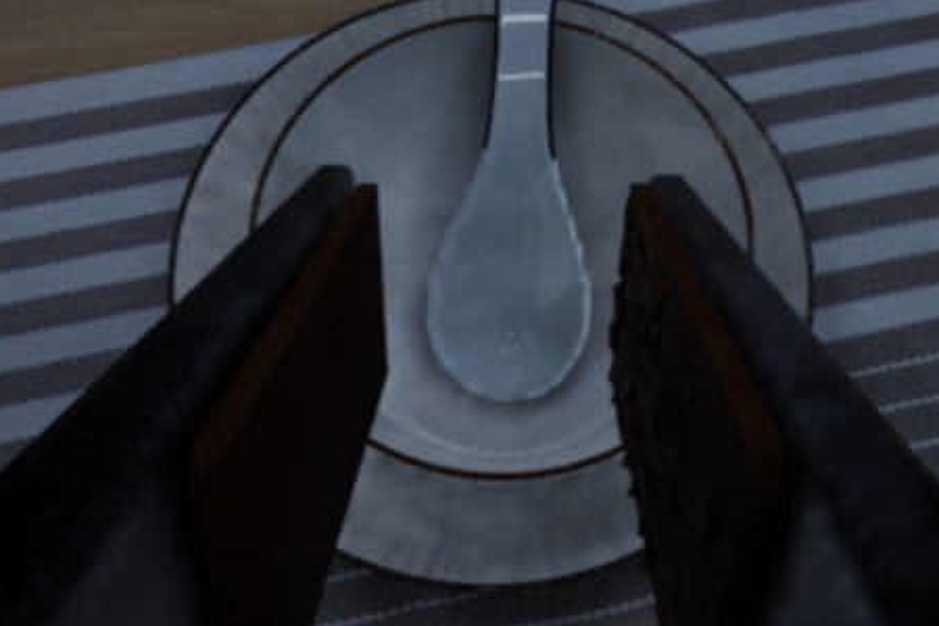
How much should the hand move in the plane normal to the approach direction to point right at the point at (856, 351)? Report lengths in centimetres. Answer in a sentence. 11.0 cm to the right and 8.3 cm down should do it.
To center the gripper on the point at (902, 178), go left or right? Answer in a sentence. That's right.
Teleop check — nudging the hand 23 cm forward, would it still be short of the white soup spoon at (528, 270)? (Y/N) N
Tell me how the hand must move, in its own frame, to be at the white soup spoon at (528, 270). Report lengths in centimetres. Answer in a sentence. Using the gripper's own axes, the move from the fingertips to the white soup spoon at (528, 270) is 0.5 cm to the right, 4.9 cm down and 11.4 cm forward.
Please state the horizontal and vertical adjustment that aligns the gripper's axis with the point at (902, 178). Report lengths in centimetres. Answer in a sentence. To line the gripper up with the point at (902, 178) in its own frame, it should move 13.4 cm to the right and 3.9 cm down.
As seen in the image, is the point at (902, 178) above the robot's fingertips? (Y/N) Y.
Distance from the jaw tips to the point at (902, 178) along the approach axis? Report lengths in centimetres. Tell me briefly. About 17.3 cm.
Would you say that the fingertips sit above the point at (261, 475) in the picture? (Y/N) Y.
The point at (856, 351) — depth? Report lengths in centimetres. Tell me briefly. Close to 23.9 cm.
